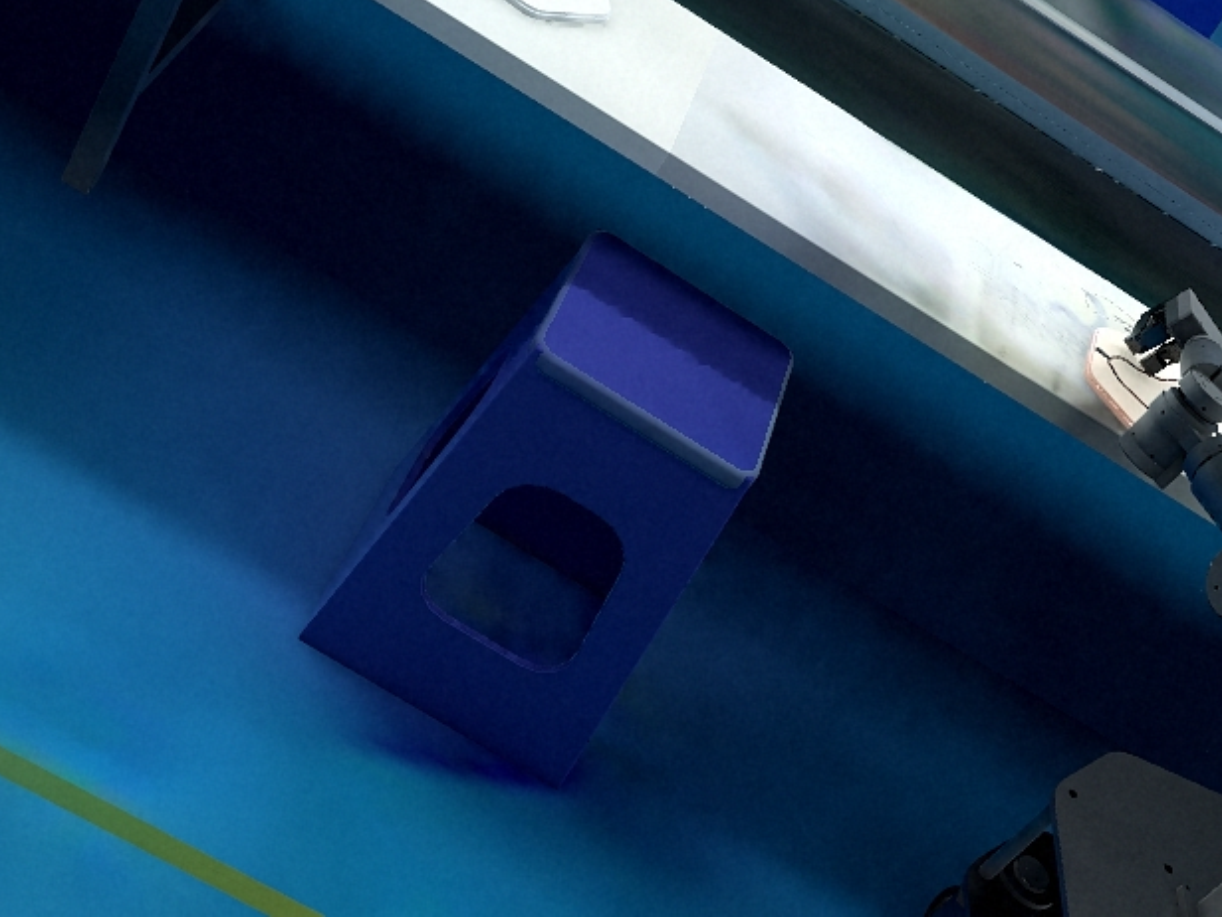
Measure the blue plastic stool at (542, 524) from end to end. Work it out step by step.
Real size ≈ 62.2 cm
Opposite edges: (423, 712), (695, 285)
Apparent size = √((695 - 423)² + (712 - 285)²) = 506 px
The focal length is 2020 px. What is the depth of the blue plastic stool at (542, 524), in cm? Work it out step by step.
Distance = focal length × real size / apparent size = 2020 × 62.2 / 506 = 248.3 cm
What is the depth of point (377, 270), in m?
3.06
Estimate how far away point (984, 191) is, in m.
2.64
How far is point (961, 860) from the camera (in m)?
2.85
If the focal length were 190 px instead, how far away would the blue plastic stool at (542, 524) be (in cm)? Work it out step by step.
Distance = focal length × real size / apparent size = 190 × 62.2 / 506 = 23.4 cm
